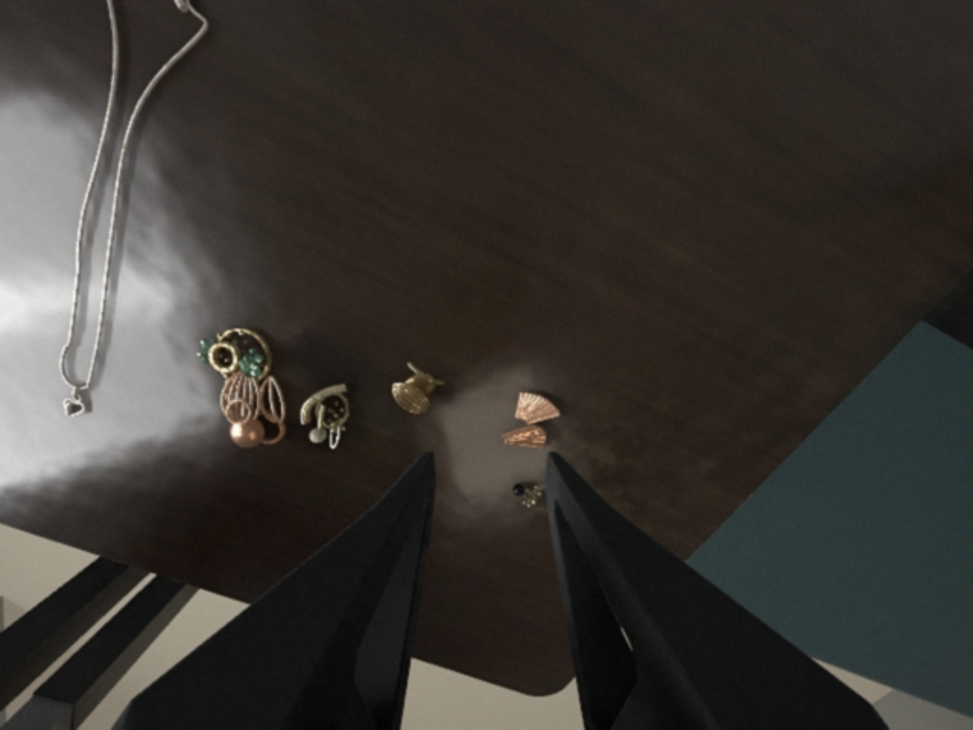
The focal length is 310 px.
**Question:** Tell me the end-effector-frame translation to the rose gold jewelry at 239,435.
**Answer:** left by 123 millimetres, down by 23 millimetres and forward by 41 millimetres

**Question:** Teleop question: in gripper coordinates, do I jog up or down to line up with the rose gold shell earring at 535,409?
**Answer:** down

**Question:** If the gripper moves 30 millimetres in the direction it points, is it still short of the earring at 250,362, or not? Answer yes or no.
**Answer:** yes

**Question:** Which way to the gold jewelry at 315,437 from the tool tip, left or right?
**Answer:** left

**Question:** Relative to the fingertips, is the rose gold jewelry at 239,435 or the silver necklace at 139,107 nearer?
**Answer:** the rose gold jewelry

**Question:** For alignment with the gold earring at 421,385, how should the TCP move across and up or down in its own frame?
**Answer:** left by 33 millimetres and up by 0 millimetres

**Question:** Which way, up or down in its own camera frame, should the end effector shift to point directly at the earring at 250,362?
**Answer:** up

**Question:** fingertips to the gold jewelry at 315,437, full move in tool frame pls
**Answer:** left by 88 millimetres, down by 25 millimetres and forward by 43 millimetres

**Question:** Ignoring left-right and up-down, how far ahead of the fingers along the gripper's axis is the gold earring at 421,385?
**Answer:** about 51 millimetres

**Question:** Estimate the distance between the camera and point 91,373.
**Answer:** about 155 millimetres

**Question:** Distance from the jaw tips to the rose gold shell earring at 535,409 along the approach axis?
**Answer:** about 48 millimetres

